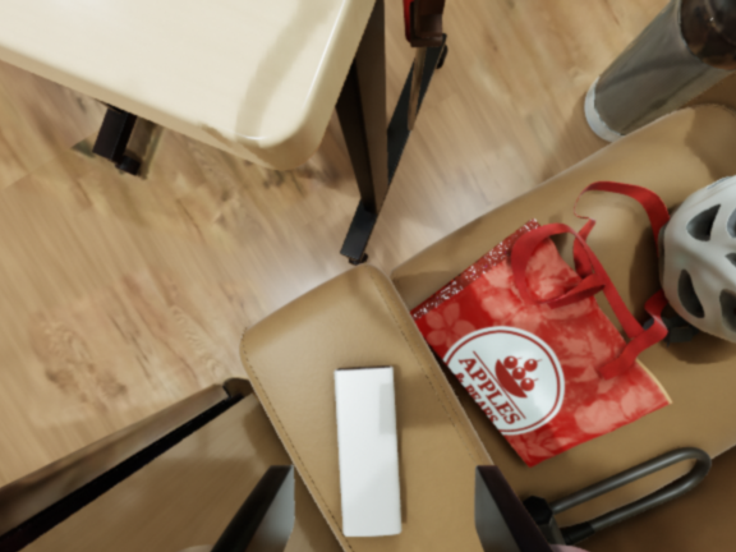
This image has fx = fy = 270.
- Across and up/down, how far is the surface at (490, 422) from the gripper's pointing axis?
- right 15.3 cm; down 12.7 cm
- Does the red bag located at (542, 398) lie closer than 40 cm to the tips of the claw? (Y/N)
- Y
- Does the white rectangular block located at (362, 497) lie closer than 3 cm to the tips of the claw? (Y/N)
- N
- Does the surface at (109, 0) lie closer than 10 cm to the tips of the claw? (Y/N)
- N
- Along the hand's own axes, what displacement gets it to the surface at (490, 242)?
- right 14.9 cm; up 14.3 cm; forward 31.4 cm
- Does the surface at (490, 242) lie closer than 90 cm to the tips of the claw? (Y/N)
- Y
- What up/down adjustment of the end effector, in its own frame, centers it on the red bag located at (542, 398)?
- down 7.1 cm
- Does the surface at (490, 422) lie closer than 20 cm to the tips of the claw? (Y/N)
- N
